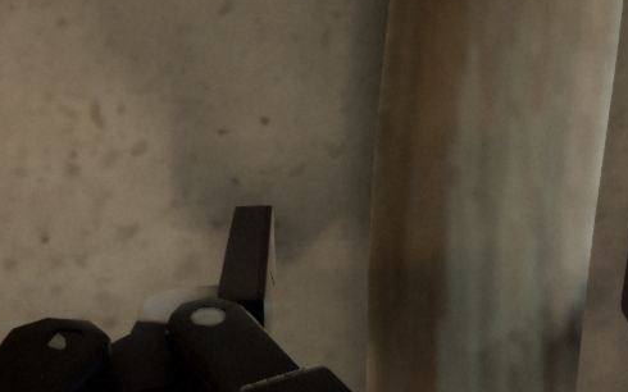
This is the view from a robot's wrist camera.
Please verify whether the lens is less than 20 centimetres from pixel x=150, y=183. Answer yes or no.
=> yes
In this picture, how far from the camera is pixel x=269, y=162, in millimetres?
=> 171 millimetres
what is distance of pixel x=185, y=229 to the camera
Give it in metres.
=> 0.174 metres
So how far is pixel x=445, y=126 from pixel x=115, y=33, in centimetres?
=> 6.0 centimetres
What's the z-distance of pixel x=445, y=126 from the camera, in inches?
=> 5.4 inches
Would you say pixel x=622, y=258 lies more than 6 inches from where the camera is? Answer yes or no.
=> yes
